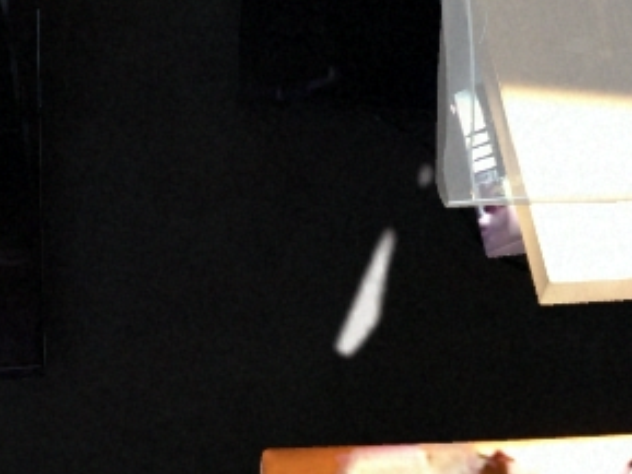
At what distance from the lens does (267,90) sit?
5.996 ft

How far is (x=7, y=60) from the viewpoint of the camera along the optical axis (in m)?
1.430

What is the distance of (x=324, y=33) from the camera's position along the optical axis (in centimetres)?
173.0

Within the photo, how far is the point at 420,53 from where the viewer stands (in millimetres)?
1756

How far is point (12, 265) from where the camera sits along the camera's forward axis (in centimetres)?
156.4

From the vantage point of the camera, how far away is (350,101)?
1.843 m

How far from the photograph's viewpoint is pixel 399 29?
1719 millimetres

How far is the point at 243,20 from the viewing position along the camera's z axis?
5.621 feet

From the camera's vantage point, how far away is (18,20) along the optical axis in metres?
1.794
